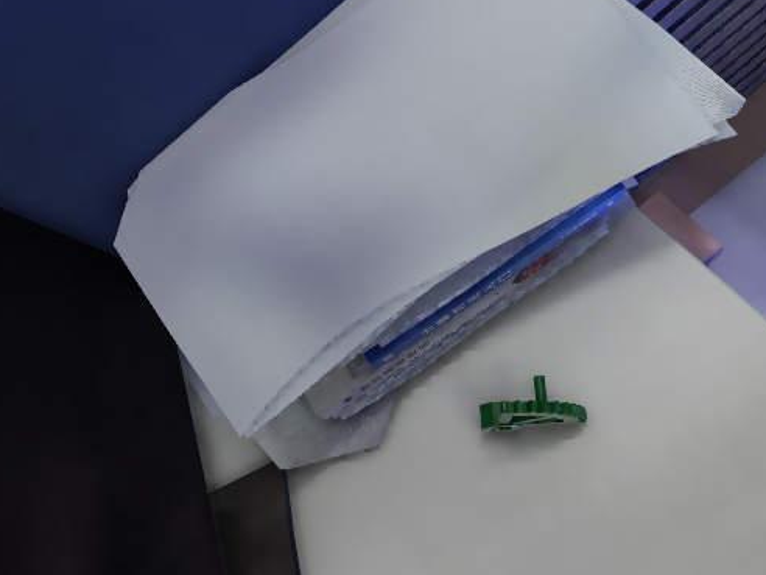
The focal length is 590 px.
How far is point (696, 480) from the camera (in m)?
0.40
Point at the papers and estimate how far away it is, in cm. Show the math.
Location: (480, 125)
Edges: (149, 301), (630, 4)
Span in pixels = √((630 − 149)² + (301 − 4)²) = 565 px
True span ≈ 40.2 cm
Distance from the camera = focal length × true span / span in pixels = 590 × 40.2 / 565 = 42.0 cm
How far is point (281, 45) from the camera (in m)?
0.49
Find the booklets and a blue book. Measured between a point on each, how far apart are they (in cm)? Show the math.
Booklets: pixel (561, 262), depth ≈ 46.8 cm
Blue book: pixel (527, 254), depth ≈ 42.7 cm
Gap in the image plane ≈ 3.7 cm
Depth gap = 46.8 − 42.7 = 4.1 cm
Straight-line distance = √(gap in the image plane² + depth gap²) = √(3.7² + 4.1²) = 5.5 cm
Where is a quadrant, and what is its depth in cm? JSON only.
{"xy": [553, 413], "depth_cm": 39.9}
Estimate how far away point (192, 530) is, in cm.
45.8
